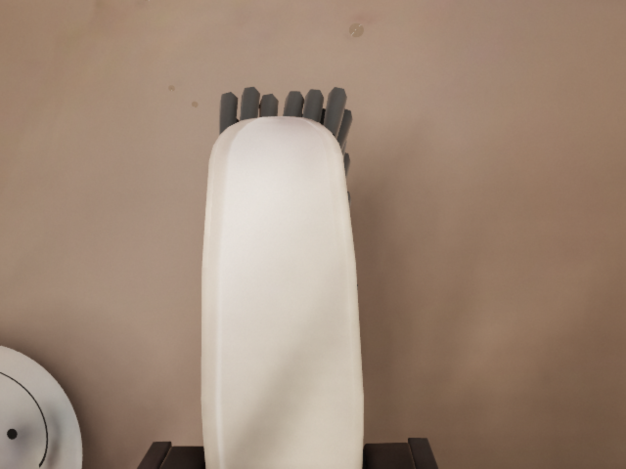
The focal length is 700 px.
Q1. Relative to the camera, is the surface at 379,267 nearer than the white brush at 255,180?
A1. no

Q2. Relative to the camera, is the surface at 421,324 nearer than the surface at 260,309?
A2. no

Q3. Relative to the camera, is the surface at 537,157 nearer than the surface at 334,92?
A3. no

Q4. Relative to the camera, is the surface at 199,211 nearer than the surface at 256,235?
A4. no

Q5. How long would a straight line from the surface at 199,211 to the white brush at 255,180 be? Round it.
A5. 13 cm

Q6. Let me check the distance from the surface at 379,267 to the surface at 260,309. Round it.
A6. 13 cm

